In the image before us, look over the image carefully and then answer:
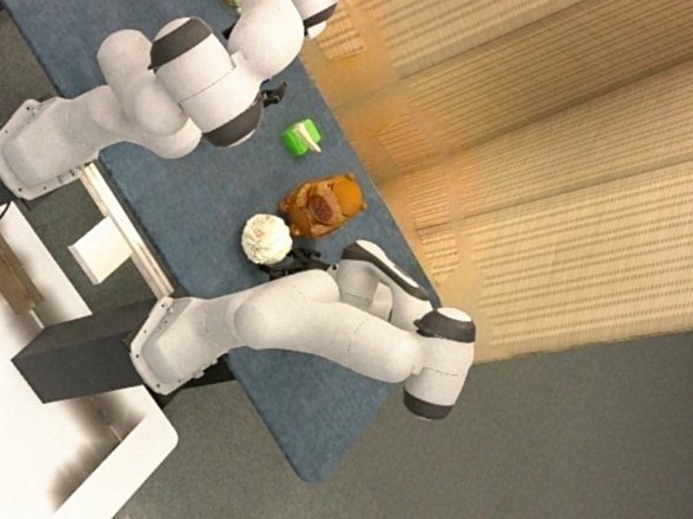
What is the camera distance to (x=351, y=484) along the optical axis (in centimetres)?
389.1

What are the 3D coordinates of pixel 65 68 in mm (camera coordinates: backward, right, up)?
(-2463, -591, 404)

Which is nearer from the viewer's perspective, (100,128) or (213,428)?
(100,128)

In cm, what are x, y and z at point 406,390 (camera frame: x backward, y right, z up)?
(-223.2, 11.4, -25.0)

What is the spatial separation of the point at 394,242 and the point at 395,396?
1.134m

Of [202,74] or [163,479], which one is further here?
[163,479]

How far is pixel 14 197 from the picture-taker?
2462mm

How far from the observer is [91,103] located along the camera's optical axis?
222.1 cm

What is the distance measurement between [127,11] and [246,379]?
2.859 ft

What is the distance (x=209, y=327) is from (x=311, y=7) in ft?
2.279

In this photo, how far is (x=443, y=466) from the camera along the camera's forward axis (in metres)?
4.242

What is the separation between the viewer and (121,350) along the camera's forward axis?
2.589 m

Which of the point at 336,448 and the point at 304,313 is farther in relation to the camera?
the point at 336,448

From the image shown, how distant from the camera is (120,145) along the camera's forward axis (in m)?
2.528

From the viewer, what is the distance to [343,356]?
2199mm

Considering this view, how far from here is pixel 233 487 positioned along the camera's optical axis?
11.571 ft

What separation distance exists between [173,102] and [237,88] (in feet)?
0.365

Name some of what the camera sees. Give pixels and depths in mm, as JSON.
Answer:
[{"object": "green block", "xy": [296, 149], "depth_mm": 2888}, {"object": "white ruffled ball", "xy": [269, 237], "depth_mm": 2672}, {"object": "brown capybara toy", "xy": [324, 202], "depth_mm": 2746}]
